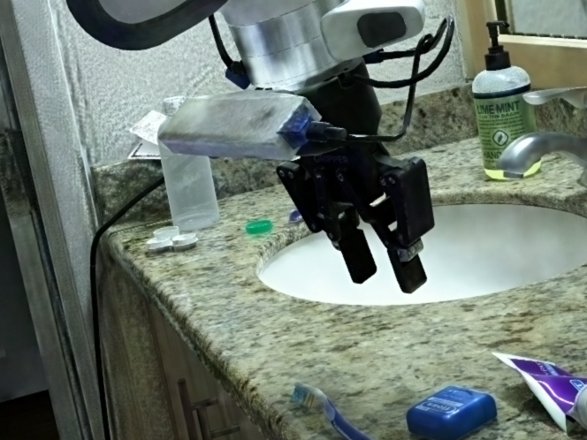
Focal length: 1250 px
1. Using depth, how far is the spot at x=26, y=18 from the power cord @ x=97, y=235 (m)?
around 0.29 metres
2. Tell me the distance between the camera and the purple toothpaste @ x=557, y=399. Report lengths in m.
around 0.80 metres
3. Range to the small blue floss box @ x=463, y=416 (m)?
around 0.80 metres
4. What's the range from the camera to the power cord @ x=97, y=235 (m)?
around 1.57 metres
5. the depth at the spot at x=406, y=314 (m)?
around 1.06 metres
6. What's the z-distance of the spot at x=43, y=147 from the camera (m)?
around 1.60 metres
7. Compute the depth of the spot at x=127, y=343 in camera coordinates. Report lengths in m.
around 1.68 metres
8. Judging from the image, how far is the small blue floss box @ x=463, y=416 from the purple toothpaste @ x=557, y=399 (m)?
around 0.06 metres
